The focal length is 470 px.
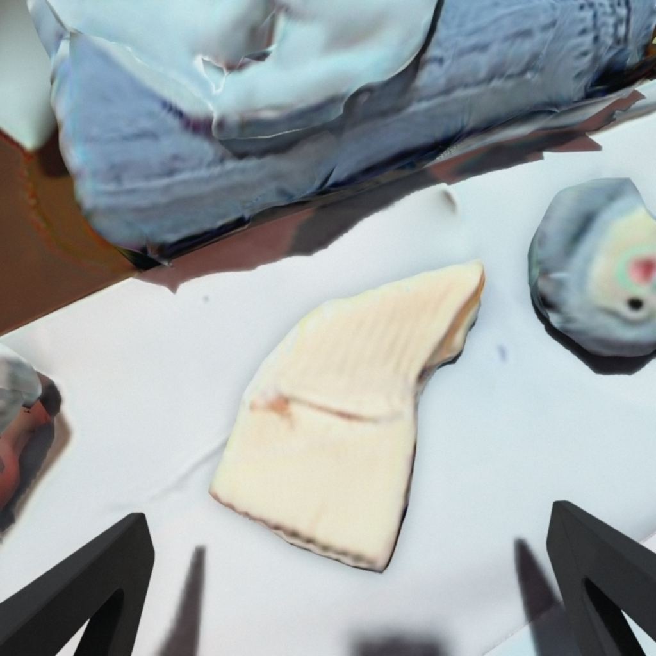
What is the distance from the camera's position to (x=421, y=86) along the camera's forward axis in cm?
15.2

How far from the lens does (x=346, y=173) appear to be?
0.545ft

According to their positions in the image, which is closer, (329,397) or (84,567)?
(84,567)

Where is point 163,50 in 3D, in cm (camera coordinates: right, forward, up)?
(-4.5, 12.8, 7.6)

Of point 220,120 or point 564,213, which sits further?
point 564,213

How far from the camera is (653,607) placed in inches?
2.76

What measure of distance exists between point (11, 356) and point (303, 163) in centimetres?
10.9

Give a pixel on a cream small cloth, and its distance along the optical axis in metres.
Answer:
[343,464], 0.142 metres

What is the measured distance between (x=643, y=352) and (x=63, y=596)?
0.529ft

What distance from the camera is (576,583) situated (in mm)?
92

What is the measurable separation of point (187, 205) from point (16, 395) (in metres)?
0.08

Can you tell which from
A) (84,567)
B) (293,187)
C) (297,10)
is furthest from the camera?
(293,187)

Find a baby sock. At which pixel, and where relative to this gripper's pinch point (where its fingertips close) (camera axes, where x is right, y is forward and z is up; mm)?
(608, 231), offset (82, 40, 74)

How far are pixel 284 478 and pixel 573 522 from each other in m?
0.08

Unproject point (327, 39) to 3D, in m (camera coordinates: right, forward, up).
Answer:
(0.000, 0.131, 0.080)

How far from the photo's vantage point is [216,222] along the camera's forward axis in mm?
162

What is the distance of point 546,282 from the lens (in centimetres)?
15.8

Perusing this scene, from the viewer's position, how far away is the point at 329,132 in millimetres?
146

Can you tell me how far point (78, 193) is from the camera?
0.478 ft
